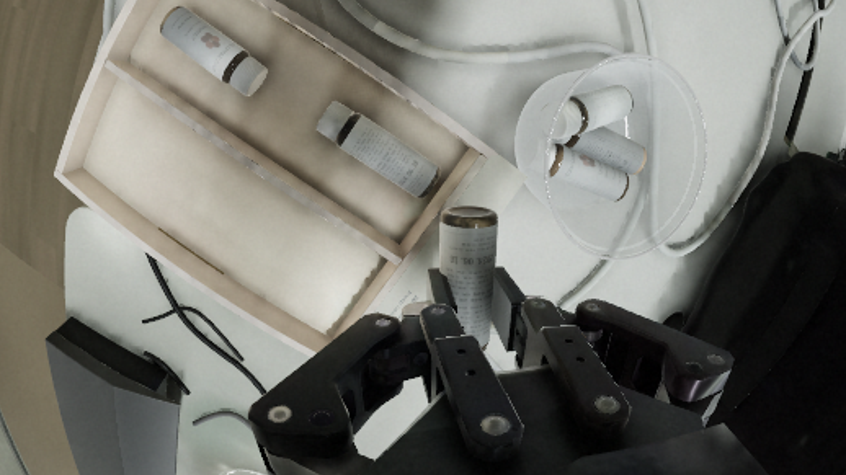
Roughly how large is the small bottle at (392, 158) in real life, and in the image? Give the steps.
Real size: about 7.8 cm
Edges: (323, 112), (434, 186)
Apparent size = sqrt((434 - 323)^2 + (186 - 112)^2) = 133 px
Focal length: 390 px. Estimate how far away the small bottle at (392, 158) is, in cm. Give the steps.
Depth = focal length * real size / apparent size = 390 * 7.8 / 133 = 22.9 cm
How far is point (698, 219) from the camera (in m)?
0.279
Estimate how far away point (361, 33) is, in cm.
22.5
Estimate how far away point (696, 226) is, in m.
0.281
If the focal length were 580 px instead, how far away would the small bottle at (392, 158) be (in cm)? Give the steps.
Depth = focal length * real size / apparent size = 580 * 7.8 / 133 = 34.0 cm
